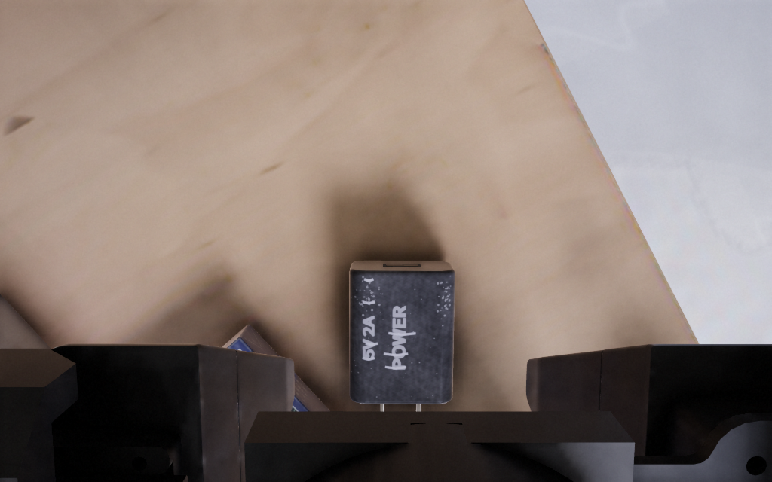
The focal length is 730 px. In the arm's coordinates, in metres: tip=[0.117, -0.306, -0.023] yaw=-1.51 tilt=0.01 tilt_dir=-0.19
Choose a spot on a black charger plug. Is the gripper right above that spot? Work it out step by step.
Black charger plug: at (412, 331)
Spot straight below the gripper: (405, 331)
Offset right in the image ≈ 0.003 m
Offset up in the image ≈ 0.000 m
Image right, in the arm's axes = (cos(yaw), sin(yaw)) = (cos(-1.51), sin(-1.51)) = (0.061, -0.998)
Image up, in the arm's axes = (-sin(yaw), cos(yaw)) = (0.998, 0.061)
Move = offset right × image right + offset up × image up = 0.003 × (0.061, -0.998) + 0.000 × (0.998, 0.061) = (0.000, -0.003) m
Goal = tip + move = (0.117, -0.306) + (0.000, -0.003) = (0.117, -0.309) m
Distance to move = √(0.000² + (-0.003)²) = 0.003 m
Lined up (within 0.02 m)? 0.003 < 0.02, so yes
